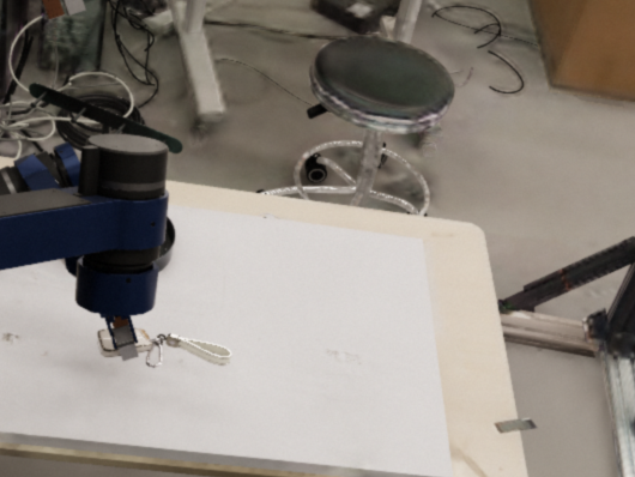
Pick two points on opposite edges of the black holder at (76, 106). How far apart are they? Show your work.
Real span ≈ 24.6 cm
Edge pixels: (30, 93), (180, 151)
Span in pixels = √((180 - 30)² + (151 - 93)²) = 161 px
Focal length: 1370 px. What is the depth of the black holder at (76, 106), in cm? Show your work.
Distance from the camera = focal length · real span / span in pixels = 1370 · 24.6 / 161 = 209.3 cm
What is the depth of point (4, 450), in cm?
177.3
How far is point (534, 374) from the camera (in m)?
3.01
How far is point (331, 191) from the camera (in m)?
3.22
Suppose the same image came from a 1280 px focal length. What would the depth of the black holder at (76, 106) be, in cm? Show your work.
Distance from the camera = focal length · real span / span in pixels = 1280 · 24.6 / 161 = 195.6 cm
